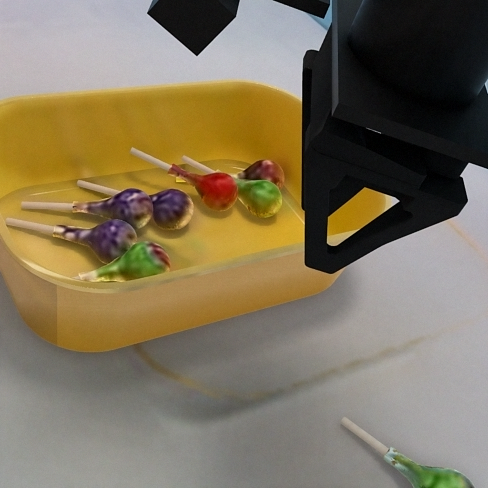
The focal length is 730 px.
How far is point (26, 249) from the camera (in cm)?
44.0
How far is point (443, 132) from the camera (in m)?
0.259
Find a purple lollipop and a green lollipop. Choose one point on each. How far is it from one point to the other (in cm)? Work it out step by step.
Purple lollipop: pixel (168, 208), depth ≈ 46.9 cm
Green lollipop: pixel (444, 481), depth ≈ 36.7 cm
Gap across the image ≈ 20.5 cm
Depth gap = 46.9 − 36.7 = 10.2 cm
Total distance = √(gap across the image² + depth gap²) = √(20.5² + 10.2²) = 22.9 cm
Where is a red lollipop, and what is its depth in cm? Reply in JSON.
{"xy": [220, 184], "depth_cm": 49.5}
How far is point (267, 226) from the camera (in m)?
0.512
